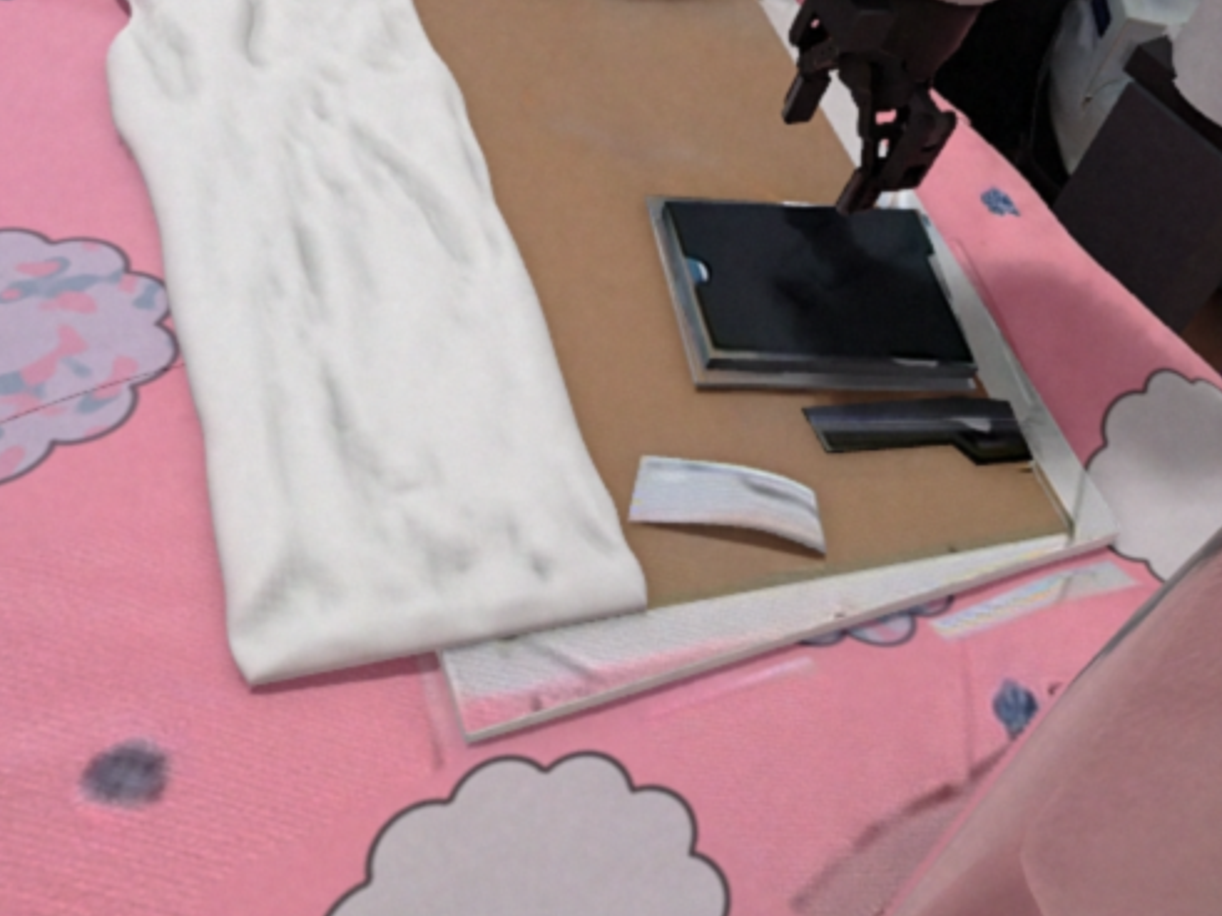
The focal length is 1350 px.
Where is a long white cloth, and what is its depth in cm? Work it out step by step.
Pixel: (275, 105)
Edges: (172, 316), (512, 240)
Span in pixels = √((512 - 172)² + (316 - 240)²) = 348 px
True span ≈ 21.6 cm
Distance from the camera = focal length · true span / span in pixels = 1350 · 21.6 / 348 = 83.8 cm
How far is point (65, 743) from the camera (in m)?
0.62
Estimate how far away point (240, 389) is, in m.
0.74
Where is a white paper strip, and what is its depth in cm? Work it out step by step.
Pixel: (785, 511)
Edges: (635, 485), (821, 516)
Span in pixels = √((821 - 635)² + (516 - 485)²) = 189 px
True span ≈ 11.4 cm
Distance from the camera = focal length · true span / span in pixels = 1350 · 11.4 / 189 = 81.4 cm
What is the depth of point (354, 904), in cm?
61.2
